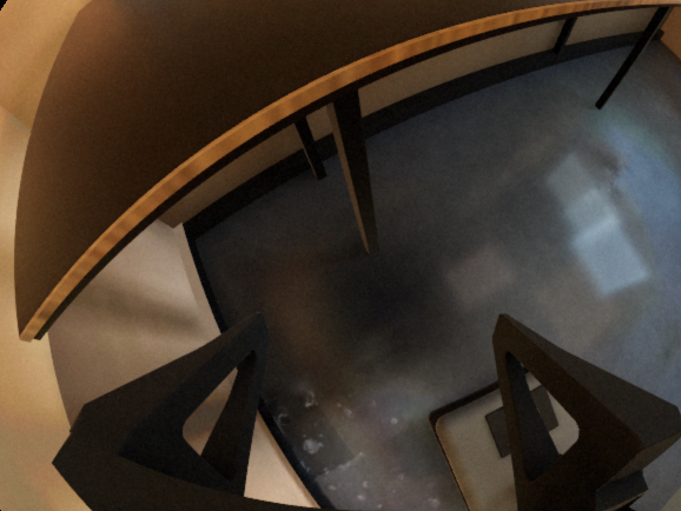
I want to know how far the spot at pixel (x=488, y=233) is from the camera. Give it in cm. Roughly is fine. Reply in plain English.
That's 104 centimetres.
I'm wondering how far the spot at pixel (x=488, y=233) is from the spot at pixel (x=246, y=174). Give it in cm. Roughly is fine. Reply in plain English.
Close to 93 centimetres.
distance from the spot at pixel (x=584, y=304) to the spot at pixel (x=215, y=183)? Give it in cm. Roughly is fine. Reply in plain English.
Roughly 145 centimetres.
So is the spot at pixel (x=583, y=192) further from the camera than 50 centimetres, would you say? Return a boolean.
true
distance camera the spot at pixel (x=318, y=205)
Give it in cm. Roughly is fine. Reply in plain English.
About 117 centimetres from the camera.
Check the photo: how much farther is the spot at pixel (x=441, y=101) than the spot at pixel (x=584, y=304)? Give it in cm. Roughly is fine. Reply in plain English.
Approximately 31 centimetres.
